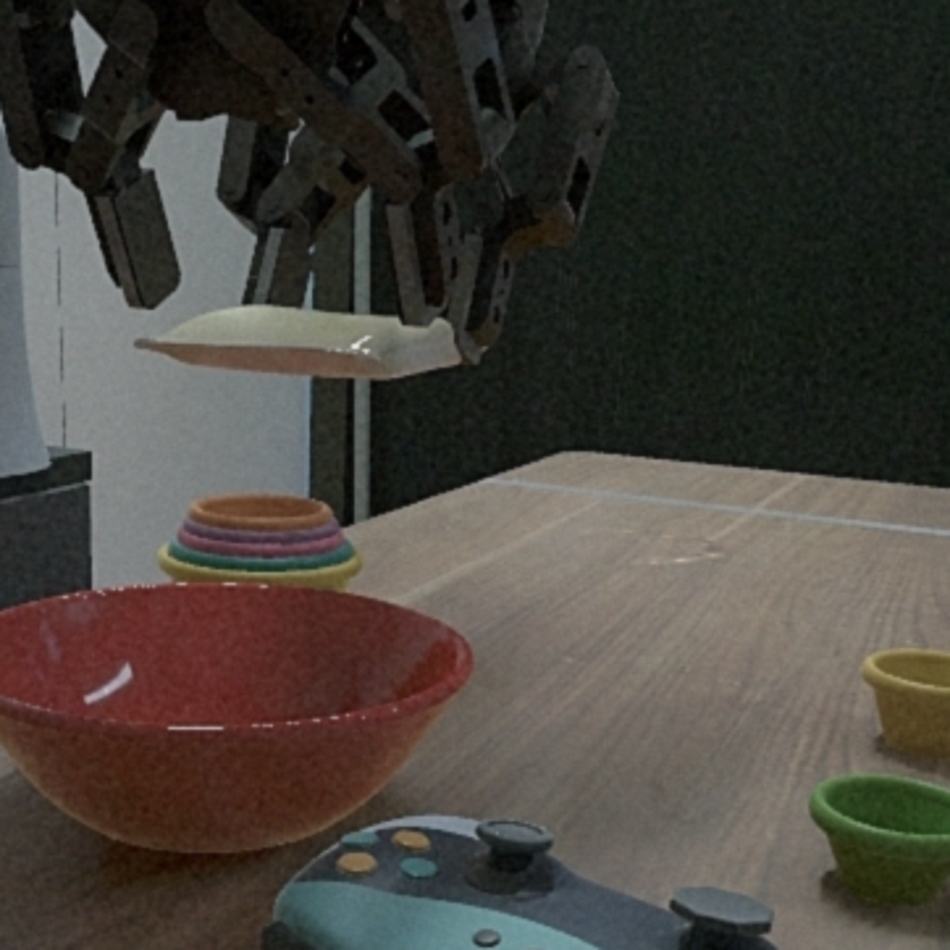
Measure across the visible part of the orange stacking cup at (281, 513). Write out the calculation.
Physical size ≈ 6.1 cm
Edges: (186, 513), (333, 513)
Size in the image = 333 - 186 = 147 px
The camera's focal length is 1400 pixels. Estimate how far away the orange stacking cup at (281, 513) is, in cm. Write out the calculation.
Distance from the camera = focal length · physical size / size in the image = 1400 · 6.1 / 147 = 58.1 cm
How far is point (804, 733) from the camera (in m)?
0.549
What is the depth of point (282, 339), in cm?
40.3
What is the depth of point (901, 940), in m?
0.383
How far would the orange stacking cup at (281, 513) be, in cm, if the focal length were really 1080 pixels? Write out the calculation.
Distance from the camera = focal length · physical size / size in the image = 1080 · 6.1 / 147 = 44.8 cm
